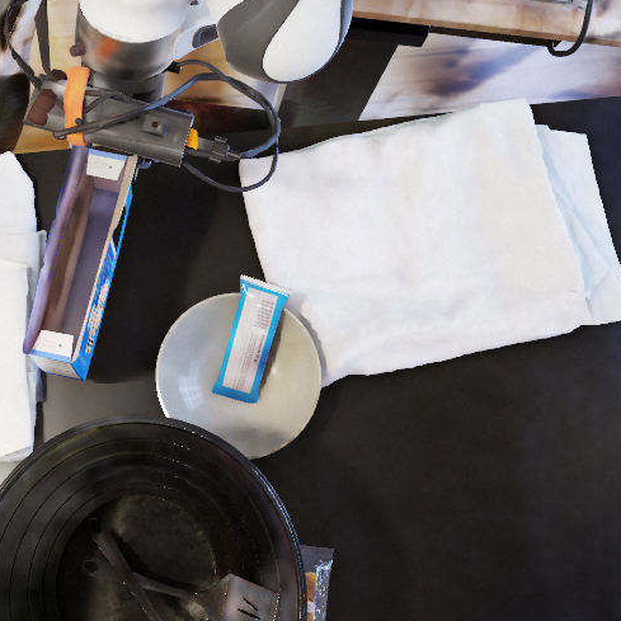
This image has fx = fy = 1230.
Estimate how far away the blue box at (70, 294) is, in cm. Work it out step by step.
Real span ≈ 21.2 cm
Opposite edges: (51, 374), (106, 152)
Apparent span = sqrt((106 - 51)^2 + (374 - 152)^2) = 229 px
Distance = focal length * real span / apparent span = 1230 * 21.2 / 229 = 113.9 cm
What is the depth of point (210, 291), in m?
1.31
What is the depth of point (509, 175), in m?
1.33
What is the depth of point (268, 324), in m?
1.24
